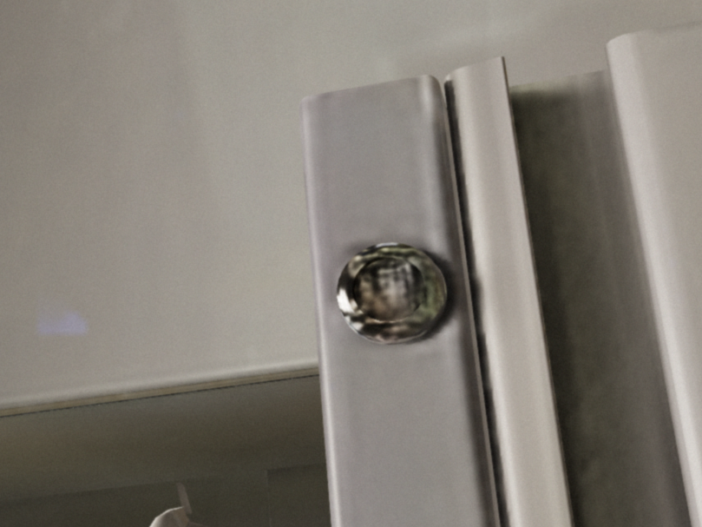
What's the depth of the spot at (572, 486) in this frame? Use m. Roughly 0.244 m from the viewpoint.
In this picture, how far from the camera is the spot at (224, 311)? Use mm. It's about 810 mm away.
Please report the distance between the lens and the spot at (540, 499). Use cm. That's 23.2 cm.
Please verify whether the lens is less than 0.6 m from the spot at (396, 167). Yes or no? Yes.
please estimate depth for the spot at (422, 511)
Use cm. 23.4 cm or so.
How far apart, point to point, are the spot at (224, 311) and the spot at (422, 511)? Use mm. Looks like 585 mm.
